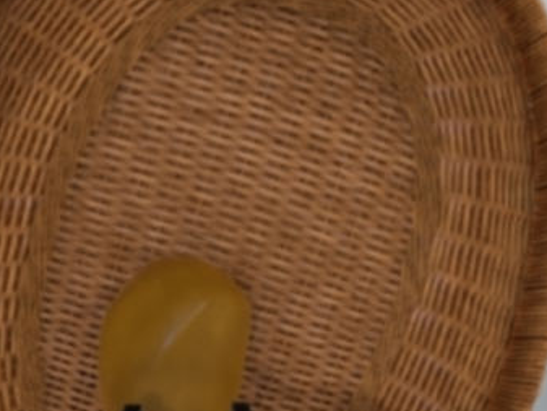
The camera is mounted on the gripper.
The segment joining the brown yellow mango seen at (151,348) and pixel (413,101) has a length of 16.1 cm.
Pixel (145,47) lies at a distance from pixel (427,137) of about 13.5 cm.
Pixel (465,176) and pixel (304,124) sit about 7.9 cm from each other.
The 3D distance between pixel (521,148) and pixel (525,82) comes to 3.0 cm.
Between pixel (465,176) and pixel (525,82), the more distant from the lens is pixel (465,176).
The brown yellow mango seen at (151,348) has a depth from the camera of 20.1 cm.
Pixel (413,101) appears at a camera distance of 26.1 cm.
